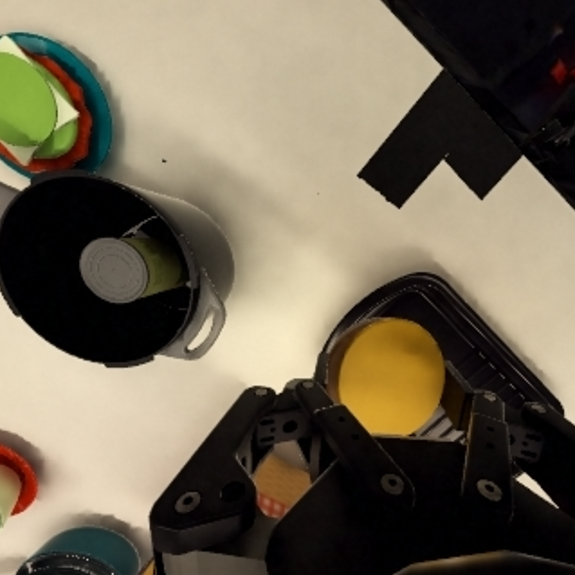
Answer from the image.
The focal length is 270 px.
Is the burger lettuce at 0,107 in excess of 0.2 m from the lens? Answer yes or no. yes
Estimate depth: the small can at 127,256. No need to be exact. Measured from the camera, the small can at 127,256 is 0.21 m away.
Need depth of the black pot at 56,237 from the camera. No need to be exact. Along the camera's viewing axis, the black pot at 56,237 is 0.23 m out.
Would you say the surface at 130,123 or the surface at 82,341 is farther from the camera? Of the surface at 130,123 and the surface at 82,341, the camera is farther from the surface at 130,123.
How much is the distance from the small can at 127,256 to the burger lettuce at 0,107? No need to be exact. Straight-line distance, the small can at 127,256 to the burger lettuce at 0,107: 0.14 m.
